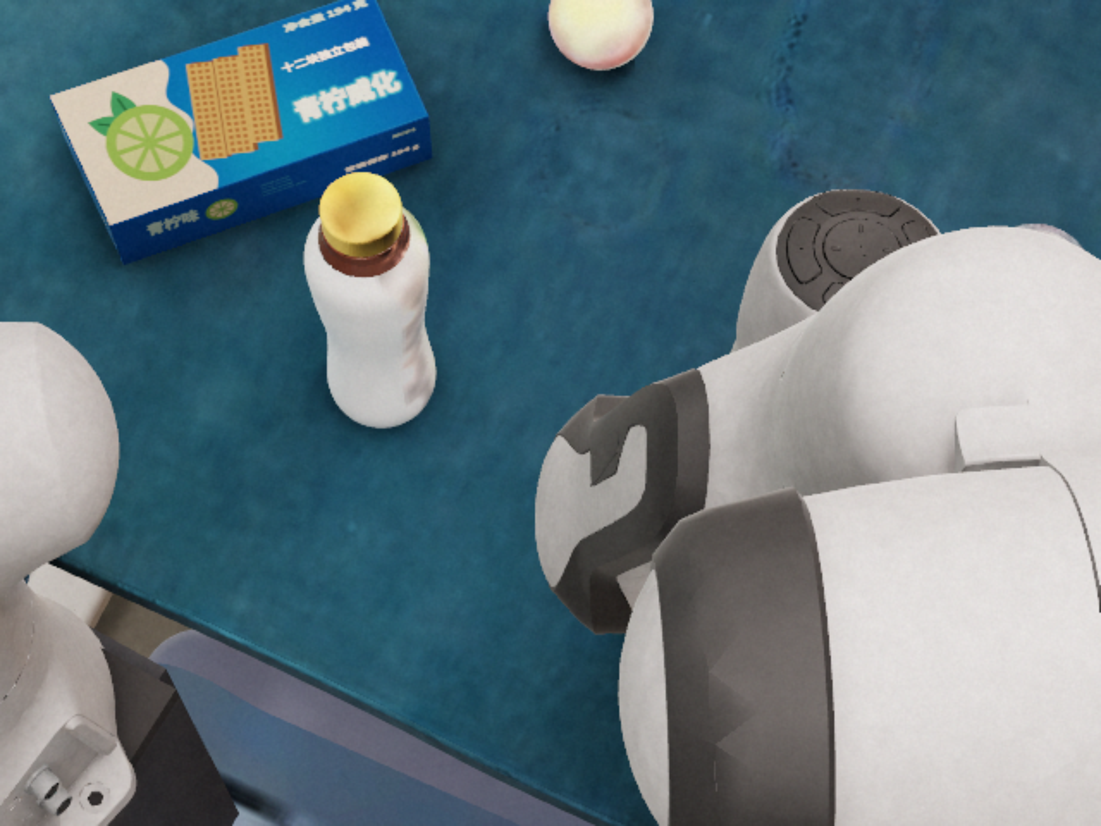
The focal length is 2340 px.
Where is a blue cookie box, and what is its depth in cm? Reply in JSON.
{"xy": [135, 150], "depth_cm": 135.0}
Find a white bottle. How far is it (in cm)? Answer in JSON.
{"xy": [372, 327], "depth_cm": 121.0}
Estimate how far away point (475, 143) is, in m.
1.409
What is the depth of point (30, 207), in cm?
139.2
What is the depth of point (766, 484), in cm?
74.4
